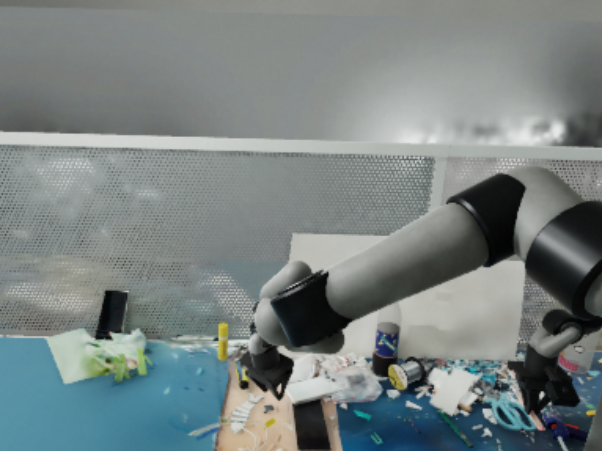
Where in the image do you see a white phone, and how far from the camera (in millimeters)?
(326, 387), 1006 millimeters

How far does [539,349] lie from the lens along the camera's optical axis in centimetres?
83.8

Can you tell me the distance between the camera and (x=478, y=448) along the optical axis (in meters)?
0.863

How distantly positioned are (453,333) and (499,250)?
2.681 feet

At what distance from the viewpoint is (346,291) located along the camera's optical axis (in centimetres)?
45.5

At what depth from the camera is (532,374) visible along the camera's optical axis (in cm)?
84.5

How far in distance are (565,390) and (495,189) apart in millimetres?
544

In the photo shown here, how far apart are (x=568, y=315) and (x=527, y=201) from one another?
1.755ft

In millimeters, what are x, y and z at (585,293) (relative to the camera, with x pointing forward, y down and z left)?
(366, 60, -241)

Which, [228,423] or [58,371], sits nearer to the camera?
[228,423]

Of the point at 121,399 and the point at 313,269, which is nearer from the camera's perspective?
the point at 121,399

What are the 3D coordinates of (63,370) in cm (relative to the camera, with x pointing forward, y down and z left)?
(102.5, 37.0, 60.1)

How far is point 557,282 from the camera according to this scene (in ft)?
1.256

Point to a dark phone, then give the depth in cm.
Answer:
[112, 302], 117.3 cm

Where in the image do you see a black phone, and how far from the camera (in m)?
[319,440], 0.853 m

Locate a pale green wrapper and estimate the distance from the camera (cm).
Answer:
[82,355], 106.1 cm

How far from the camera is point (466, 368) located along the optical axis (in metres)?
1.146

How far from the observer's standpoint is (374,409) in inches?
38.03

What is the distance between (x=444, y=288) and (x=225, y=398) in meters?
0.645

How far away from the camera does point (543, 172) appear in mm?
456
